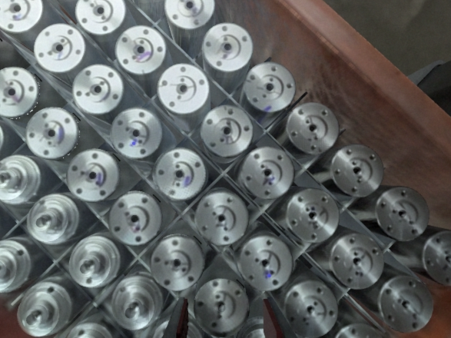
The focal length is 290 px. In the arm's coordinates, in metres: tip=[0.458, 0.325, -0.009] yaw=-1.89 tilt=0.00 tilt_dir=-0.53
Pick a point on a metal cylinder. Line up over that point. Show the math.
Metal cylinder: pixel (233, 135)
Spot straight below the gripper: (225, 307)
Error right in the picture ≈ 0.007 m
Error up in the picture ≈ 0.120 m
Picture right, in the arm's axes = (cos(yaw), sin(yaw)) = (cos(-1.89), sin(-1.89)) = (-0.314, -0.949)
Picture up, in the arm's axes = (-sin(yaw), cos(yaw)) = (0.949, -0.314)
Move = error right × picture right + error up × picture up = 0.007 × (-0.314, -0.949) + 0.120 × (0.949, -0.314) = (0.112, -0.044) m
Target = tip + move = (0.458, 0.325) + (0.112, -0.044) = (0.570, 0.281) m
Length of the move = √(0.112² + (-0.044)²) = 0.120 m
Lined up before the move (within 0.02 m)? 0.120 ≥ 0.02, so no
